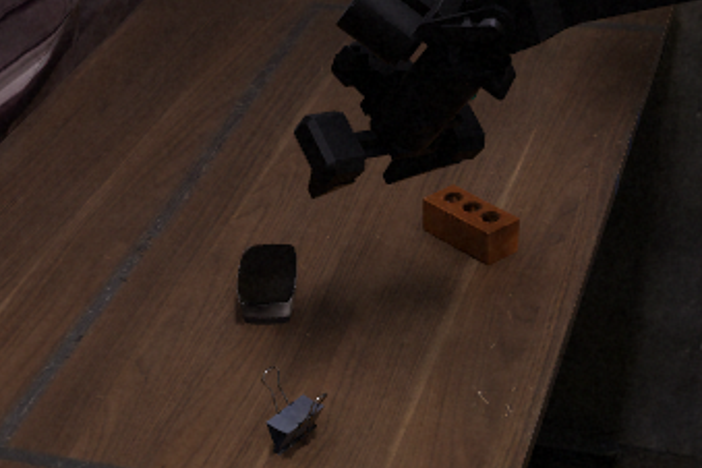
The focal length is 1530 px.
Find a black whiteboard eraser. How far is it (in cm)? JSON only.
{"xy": [264, 276], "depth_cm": 153.9}
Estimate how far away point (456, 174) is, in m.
1.742
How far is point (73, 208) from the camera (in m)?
1.736
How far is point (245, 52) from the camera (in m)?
2.052
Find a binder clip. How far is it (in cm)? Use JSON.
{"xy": [290, 427], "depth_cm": 133.2}
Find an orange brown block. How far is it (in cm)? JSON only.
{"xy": [495, 235], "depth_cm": 156.4}
